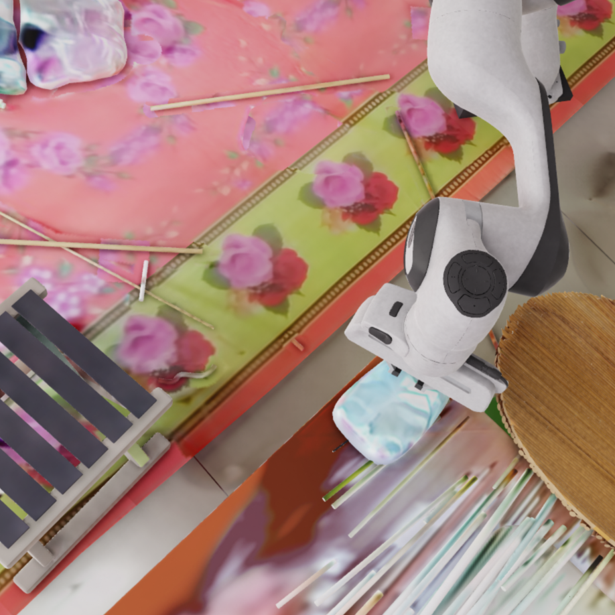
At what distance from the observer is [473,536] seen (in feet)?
4.264

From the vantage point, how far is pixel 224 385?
62.08 inches

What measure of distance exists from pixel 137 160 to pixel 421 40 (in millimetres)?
623

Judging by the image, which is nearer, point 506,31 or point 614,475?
point 506,31

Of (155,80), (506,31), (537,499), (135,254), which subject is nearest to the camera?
(506,31)

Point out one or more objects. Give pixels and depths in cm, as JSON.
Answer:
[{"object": "folding stool", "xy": [25, 333], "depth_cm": 132.4}, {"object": "long thin stick", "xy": [378, 78], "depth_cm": 186.9}, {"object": "pale rounded slab", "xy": [77, 43], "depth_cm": 176.3}]

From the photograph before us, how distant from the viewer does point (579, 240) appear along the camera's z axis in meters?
1.790

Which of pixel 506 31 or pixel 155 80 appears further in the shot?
pixel 155 80

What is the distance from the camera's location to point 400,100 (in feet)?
6.115

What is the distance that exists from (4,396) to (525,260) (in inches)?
33.00

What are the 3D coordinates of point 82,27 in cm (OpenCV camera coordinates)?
(-40.7, -50.7, 177.9)

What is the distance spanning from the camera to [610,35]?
2.008 m

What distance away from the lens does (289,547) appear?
4.133 ft

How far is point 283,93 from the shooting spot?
6.010ft

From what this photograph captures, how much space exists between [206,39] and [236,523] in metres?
0.992

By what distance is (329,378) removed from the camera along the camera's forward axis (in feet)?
5.278

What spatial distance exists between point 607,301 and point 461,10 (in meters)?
0.718

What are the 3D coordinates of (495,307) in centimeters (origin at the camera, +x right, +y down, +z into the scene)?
(19.6, 0.0, 102.0)
